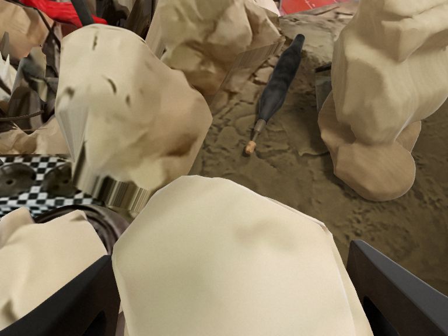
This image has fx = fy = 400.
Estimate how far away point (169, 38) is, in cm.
36.0
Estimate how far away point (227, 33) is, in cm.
37.9
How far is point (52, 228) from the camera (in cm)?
22.0
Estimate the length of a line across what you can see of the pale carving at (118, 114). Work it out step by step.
True span ~ 11.2 cm
Edge pixels: (73, 169), (162, 61)
Apparent span = sqrt((162 - 73)**2 + (169 - 61)**2) = 140 px
